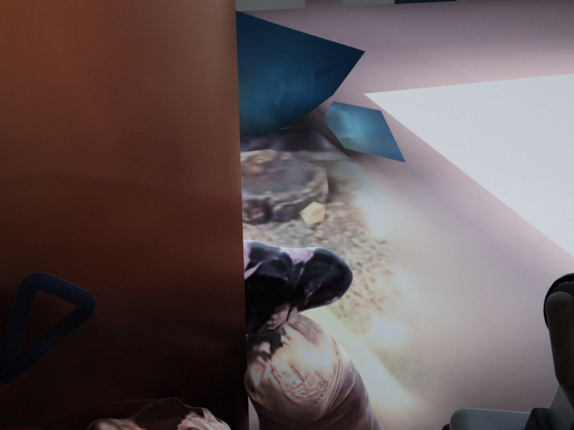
Along the camera's viewing axis, the spot at x=505, y=425 is 129.1 centimeters out.
Of the spot at x=58, y=294 and the spot at x=287, y=269, the camera is farther from the spot at x=287, y=269.
From the lens, the spot at x=266, y=246 is about 104.1 centimeters away.
